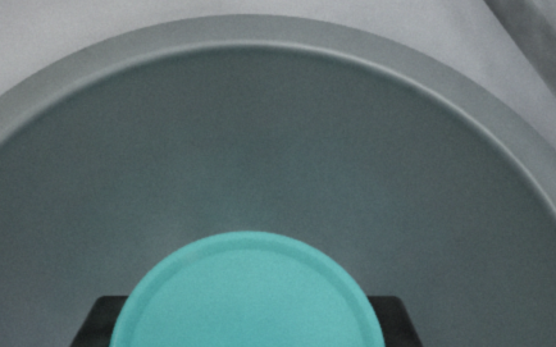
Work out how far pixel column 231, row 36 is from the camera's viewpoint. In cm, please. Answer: 19 cm.
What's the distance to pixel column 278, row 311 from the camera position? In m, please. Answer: 0.11 m.
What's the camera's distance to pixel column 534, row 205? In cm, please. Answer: 17 cm.
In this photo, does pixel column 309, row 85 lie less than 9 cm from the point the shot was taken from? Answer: No.
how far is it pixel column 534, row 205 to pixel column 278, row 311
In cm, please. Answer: 8 cm.
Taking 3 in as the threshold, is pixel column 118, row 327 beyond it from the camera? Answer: Yes.
